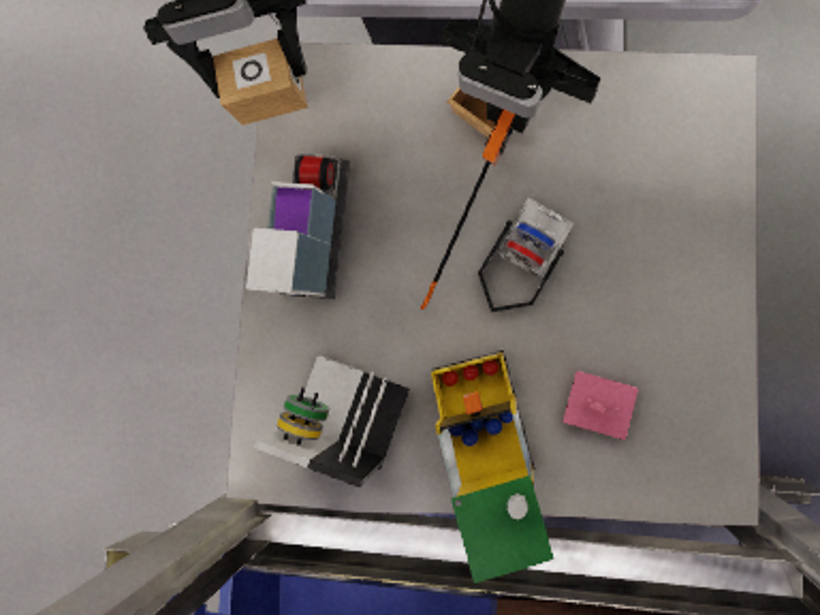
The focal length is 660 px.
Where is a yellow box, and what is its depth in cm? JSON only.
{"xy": [500, 472], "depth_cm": 70.5}
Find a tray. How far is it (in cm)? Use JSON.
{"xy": [539, 212], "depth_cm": 77.1}
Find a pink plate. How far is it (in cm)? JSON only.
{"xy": [607, 408], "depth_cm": 70.7}
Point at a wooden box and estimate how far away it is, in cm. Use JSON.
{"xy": [248, 82], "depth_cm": 69.5}
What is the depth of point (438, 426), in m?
0.66
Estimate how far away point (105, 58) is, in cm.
166.0
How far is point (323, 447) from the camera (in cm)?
70.0
